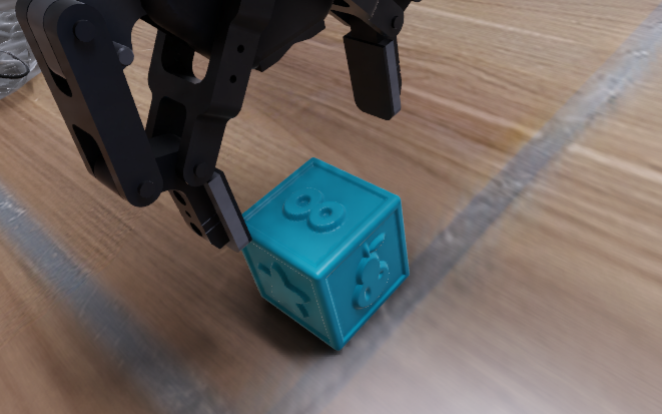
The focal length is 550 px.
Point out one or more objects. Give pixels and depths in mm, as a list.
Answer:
- teal cube (322, 222): 229 mm

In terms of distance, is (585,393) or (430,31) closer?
(585,393)

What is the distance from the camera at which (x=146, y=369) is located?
261 millimetres

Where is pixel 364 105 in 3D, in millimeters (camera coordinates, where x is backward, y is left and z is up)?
(-252, -15, 46)

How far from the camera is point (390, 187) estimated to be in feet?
1.053

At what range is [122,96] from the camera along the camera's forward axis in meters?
0.145

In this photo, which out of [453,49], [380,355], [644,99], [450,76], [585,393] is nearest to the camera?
[585,393]

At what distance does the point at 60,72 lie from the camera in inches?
5.51

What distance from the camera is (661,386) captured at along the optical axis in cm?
21.4

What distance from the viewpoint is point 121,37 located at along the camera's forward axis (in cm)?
14.6

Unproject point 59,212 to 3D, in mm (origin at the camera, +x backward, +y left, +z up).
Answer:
(-359, 176, -3)

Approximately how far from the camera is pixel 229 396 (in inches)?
9.56

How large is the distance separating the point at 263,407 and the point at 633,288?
0.172 meters

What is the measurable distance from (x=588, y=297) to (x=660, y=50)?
0.222 metres

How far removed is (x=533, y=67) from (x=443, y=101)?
7.1 cm

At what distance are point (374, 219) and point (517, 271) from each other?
0.277ft

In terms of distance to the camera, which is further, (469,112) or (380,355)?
(469,112)

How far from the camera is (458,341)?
243 mm
